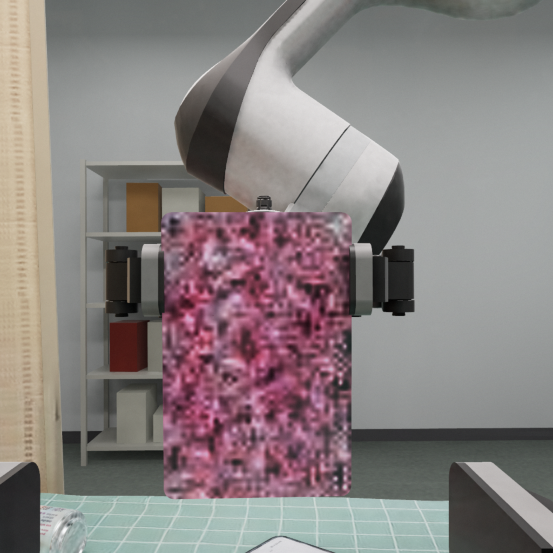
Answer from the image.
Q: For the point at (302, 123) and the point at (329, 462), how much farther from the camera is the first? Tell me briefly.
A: That's about 0.222 m.
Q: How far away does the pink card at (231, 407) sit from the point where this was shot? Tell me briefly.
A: Depth: 0.173 m.
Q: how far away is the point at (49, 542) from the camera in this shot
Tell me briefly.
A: The depth is 0.603 m.
